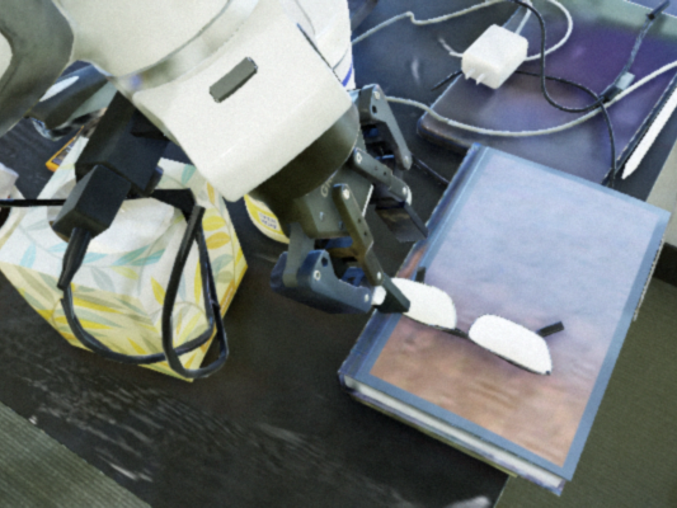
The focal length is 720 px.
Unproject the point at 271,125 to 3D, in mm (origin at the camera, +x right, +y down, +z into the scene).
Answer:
(-25, -47, 265)

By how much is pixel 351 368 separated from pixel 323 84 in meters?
0.28

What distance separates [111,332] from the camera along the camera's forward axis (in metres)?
0.53

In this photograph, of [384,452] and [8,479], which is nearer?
[384,452]

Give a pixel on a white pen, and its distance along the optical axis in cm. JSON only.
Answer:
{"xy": [639, 150], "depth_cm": 64.6}

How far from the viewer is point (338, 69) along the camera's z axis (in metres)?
0.49

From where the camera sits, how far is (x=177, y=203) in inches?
19.06

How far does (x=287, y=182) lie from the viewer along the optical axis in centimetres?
34.4

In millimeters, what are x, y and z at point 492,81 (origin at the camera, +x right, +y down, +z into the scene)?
(148, -166, 686)

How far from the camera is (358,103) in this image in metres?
0.41

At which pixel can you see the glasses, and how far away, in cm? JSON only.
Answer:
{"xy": [517, 342], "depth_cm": 48.9}

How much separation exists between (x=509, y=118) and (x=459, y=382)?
0.29m

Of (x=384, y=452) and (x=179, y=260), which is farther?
(x=384, y=452)

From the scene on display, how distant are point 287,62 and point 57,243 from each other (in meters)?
0.29

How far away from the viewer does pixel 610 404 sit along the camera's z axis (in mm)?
1269

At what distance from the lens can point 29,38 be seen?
257 mm

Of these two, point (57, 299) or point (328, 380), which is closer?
point (57, 299)

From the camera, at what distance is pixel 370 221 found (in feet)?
2.10

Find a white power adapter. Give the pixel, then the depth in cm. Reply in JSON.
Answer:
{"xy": [504, 56], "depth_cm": 67.5}

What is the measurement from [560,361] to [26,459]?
1125 mm
